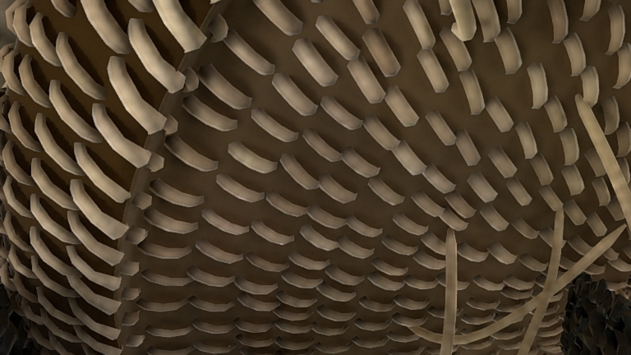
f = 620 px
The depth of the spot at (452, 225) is ten centimetres.
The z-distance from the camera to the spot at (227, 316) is ten centimetres.
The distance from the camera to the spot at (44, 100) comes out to seven centimetres.
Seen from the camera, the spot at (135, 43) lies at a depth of seven centimetres.
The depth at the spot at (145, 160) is seven centimetres.
